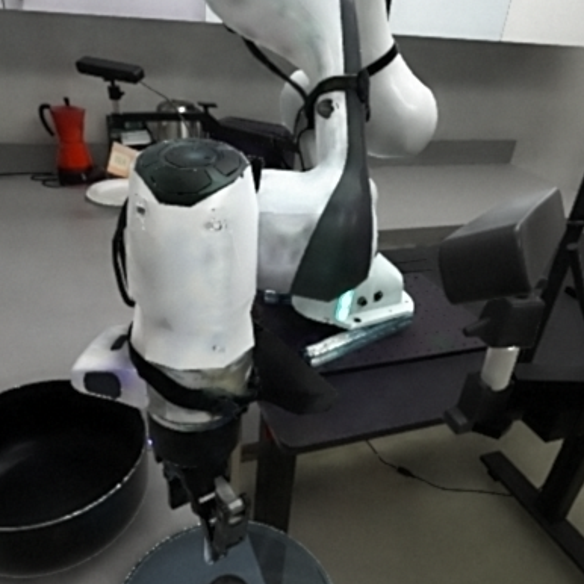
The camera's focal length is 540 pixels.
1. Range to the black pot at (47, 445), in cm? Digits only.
75
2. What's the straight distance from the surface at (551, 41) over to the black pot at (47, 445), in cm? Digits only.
197
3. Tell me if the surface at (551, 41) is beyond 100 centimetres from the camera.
yep
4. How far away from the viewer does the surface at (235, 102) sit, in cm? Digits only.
194
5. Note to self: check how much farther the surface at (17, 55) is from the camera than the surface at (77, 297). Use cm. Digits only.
52
